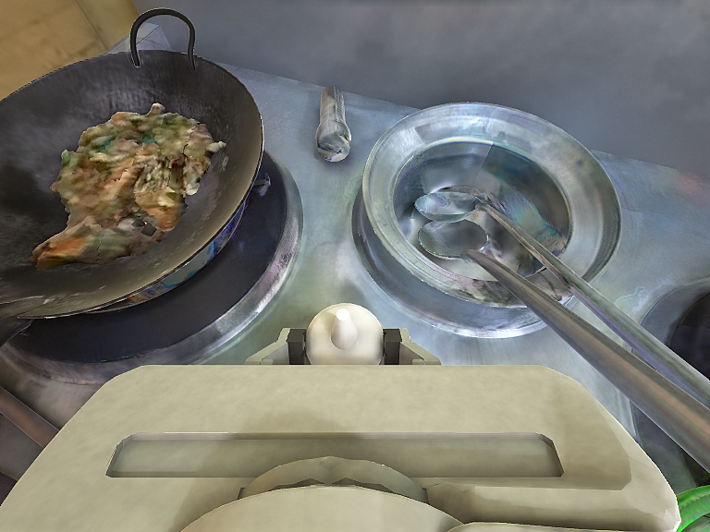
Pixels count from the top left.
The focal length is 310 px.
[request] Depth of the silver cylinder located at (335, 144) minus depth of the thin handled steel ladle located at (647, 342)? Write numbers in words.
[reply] Twenty-two centimetres.
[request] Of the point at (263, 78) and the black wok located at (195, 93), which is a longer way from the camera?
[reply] The point at (263, 78).
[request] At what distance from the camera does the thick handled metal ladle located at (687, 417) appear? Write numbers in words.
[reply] Sixteen centimetres.
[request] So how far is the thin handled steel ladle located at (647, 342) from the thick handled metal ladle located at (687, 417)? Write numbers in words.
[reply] Eleven centimetres.
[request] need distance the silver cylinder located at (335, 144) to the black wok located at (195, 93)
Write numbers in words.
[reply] Twenty centimetres.
